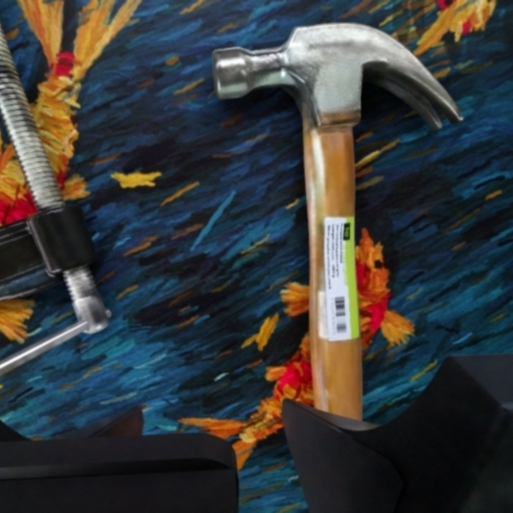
Q: How much should the end effector move right or left, up or down, and forward or back to get to the hammer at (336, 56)? No need to be exact.
A: 3 inches right / 6 inches up / 4 inches forward.
Q: Is the surface at (151, 332) leftward or rightward of the gripper?
A: Left.
Q: How far off is the surface at (442, 101) from the fingertips in each gripper direction? No need to be exact.
A: 5 inches right / 5 inches up / 3 inches forward.
Q: Forward gap along the gripper's pointing direction between gripper tips and the surface at (151, 332)? No need to be exact.
A: ~3 inches.
Q: Is 3 inches more than the distance from the fingertips to the surface at (91, 353)?
A: No.
